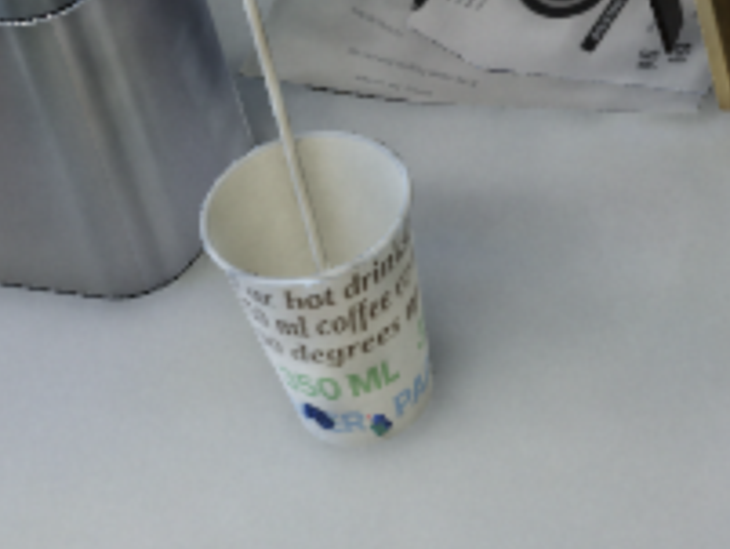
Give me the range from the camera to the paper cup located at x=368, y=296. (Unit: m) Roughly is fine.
2.0
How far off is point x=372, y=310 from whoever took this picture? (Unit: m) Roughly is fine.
2.0
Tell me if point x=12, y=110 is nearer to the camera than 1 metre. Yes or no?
No.
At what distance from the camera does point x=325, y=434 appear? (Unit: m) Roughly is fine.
2.0
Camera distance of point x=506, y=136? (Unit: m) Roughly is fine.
2.2
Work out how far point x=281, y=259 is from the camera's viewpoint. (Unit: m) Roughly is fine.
2.0
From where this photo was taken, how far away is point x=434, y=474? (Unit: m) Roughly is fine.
2.0
